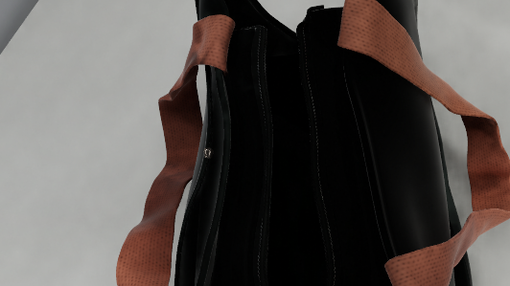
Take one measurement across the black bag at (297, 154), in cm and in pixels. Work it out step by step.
Real size: about 20.2 cm
Endpoints: (166, 154), (507, 154)
Size in the image = 507 - 166 = 341 px
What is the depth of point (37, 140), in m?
0.516
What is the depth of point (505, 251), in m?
0.423
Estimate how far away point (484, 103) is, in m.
0.450
